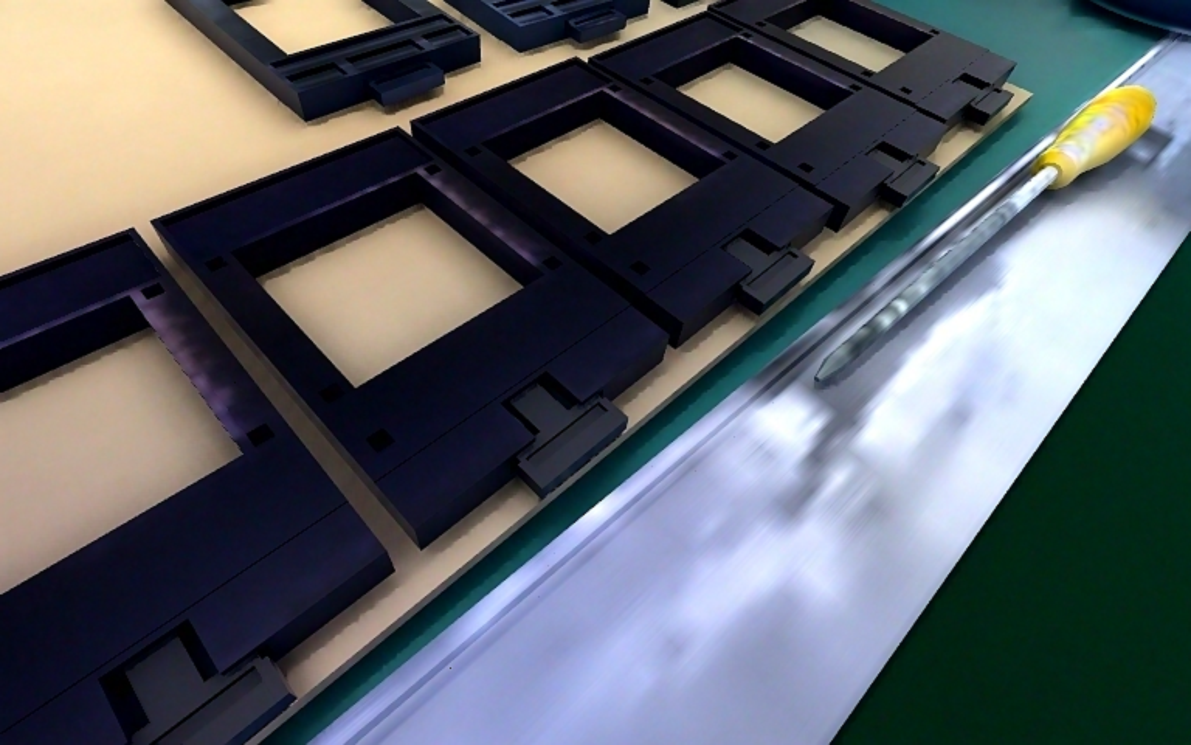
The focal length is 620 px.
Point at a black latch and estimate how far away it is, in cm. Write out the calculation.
Location: (396, 92)
Edge pixels: (369, 94), (443, 69)
Span in the image = sqrt((443 - 369)**2 + (94 - 69)**2) = 78 px
True span ~ 2.0 cm
Depth = focal length * true span / span in the image = 620 * 2.0 / 78 = 15.9 cm
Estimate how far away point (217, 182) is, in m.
0.132
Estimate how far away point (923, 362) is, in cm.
12.6
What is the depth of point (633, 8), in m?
0.197
